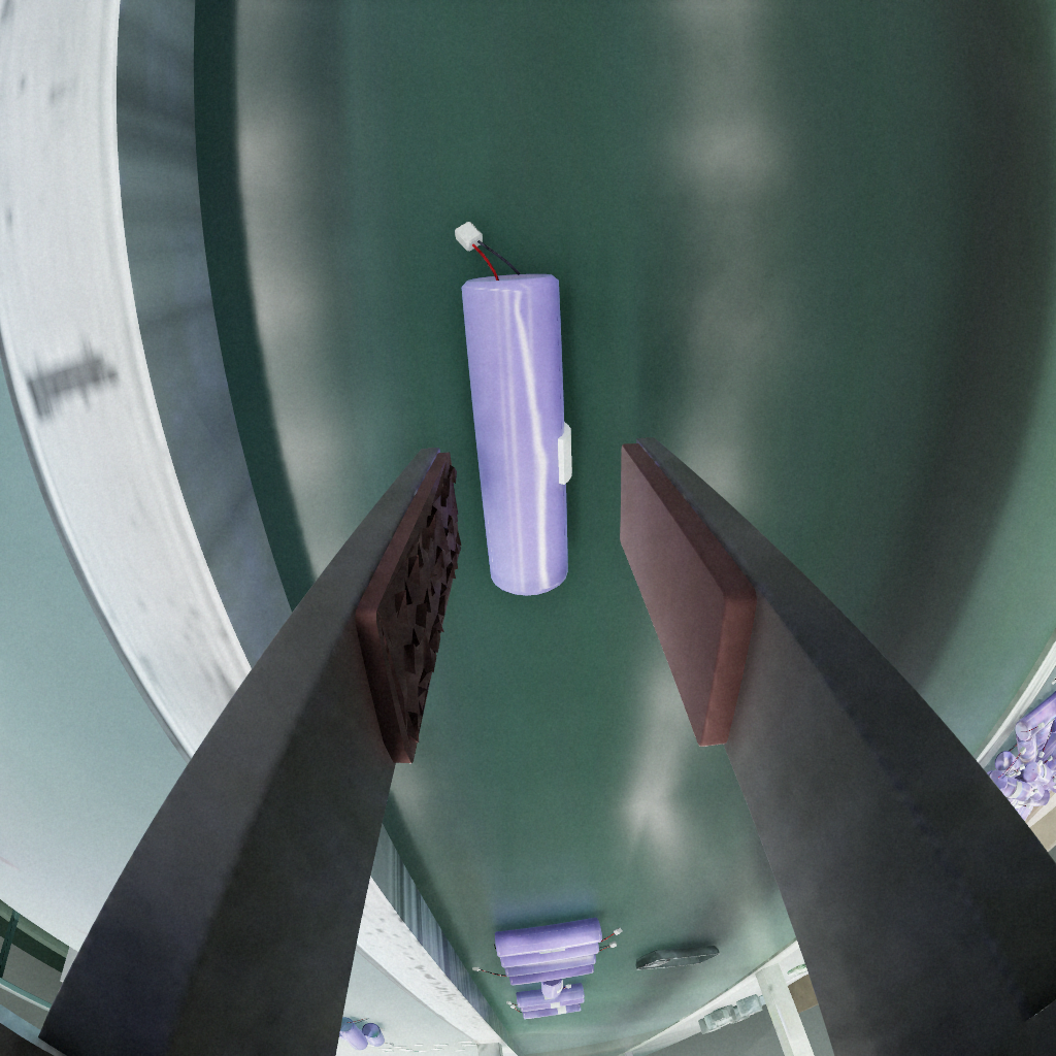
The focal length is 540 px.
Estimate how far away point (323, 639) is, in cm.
4.0
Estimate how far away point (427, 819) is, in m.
0.194
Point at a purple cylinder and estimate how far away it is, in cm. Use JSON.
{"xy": [528, 350], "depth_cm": 9.1}
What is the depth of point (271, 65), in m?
0.070
